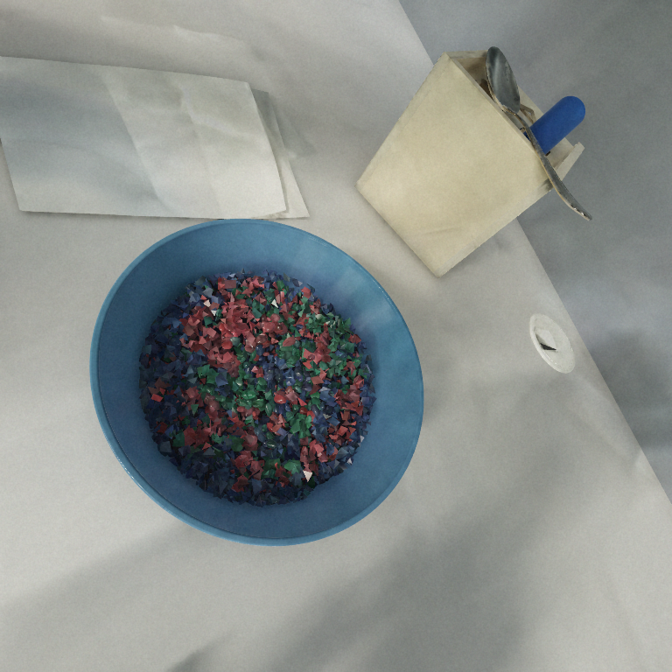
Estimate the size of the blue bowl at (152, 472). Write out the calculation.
Actual size ≈ 17.0 cm
Edge pixels: (133, 259), (378, 504)
Size in pixels = √((378 - 133)² + (504 - 259)²) = 346 px
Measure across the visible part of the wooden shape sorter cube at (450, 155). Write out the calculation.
Actual size ≈ 13.9 cm
Edge pixels: (409, 103), (505, 225)
Size in pixels = √((505 - 409)² + (225 - 103)²) = 155 px
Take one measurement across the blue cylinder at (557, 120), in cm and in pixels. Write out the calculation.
Actual size ≈ 2.8 cm
Edge pixels: (548, 110), (568, 133)
Size in pixels = √((568 - 548)² + (133 - 110)²) = 30 px
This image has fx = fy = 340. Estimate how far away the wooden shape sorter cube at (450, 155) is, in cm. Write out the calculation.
Distance = focal length · actual size / size in pixels = 340 · 13.9 / 155 = 30.5 cm
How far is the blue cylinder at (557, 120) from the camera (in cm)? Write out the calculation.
Distance = focal length · actual size / size in pixels = 340 · 2.8 / 30 = 31.7 cm
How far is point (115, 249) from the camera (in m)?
0.227
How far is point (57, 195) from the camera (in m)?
0.222
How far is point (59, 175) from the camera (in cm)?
22.8
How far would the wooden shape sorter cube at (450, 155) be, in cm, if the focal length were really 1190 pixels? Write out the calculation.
Distance = focal length · actual size / size in pixels = 1190 · 13.9 / 155 = 106.7 cm
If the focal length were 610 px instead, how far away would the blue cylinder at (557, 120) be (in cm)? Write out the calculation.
Distance = focal length · actual size / size in pixels = 610 · 2.8 / 30 = 56.9 cm
